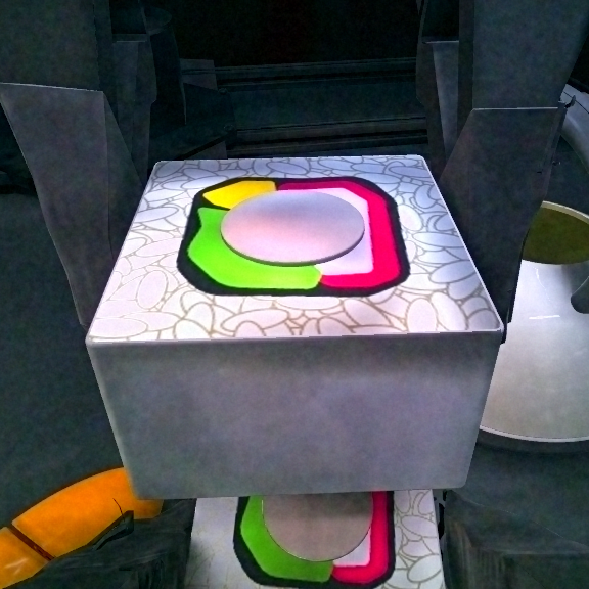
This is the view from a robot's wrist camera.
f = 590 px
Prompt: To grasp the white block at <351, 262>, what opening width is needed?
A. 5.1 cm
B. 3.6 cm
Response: B.

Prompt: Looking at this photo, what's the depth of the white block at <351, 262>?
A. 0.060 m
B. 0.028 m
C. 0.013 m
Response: A.

